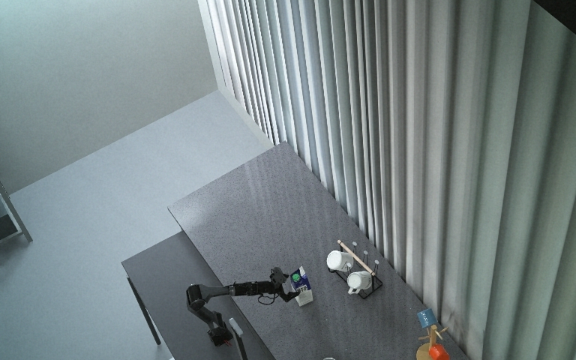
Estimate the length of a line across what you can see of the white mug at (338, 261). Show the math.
Actual span ~ 12.4 cm
Edges: (327, 261), (353, 261)
Apparent span = 353 - 327 = 26 px
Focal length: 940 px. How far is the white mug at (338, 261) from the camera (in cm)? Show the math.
Depth = focal length * actual span / apparent span = 940 * 12.4 / 26 = 448.3 cm
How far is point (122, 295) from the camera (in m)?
5.556
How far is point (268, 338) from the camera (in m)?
4.357
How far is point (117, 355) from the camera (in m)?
5.321
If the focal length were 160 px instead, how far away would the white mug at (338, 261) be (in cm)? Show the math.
Depth = focal length * actual span / apparent span = 160 * 12.4 / 26 = 76.3 cm
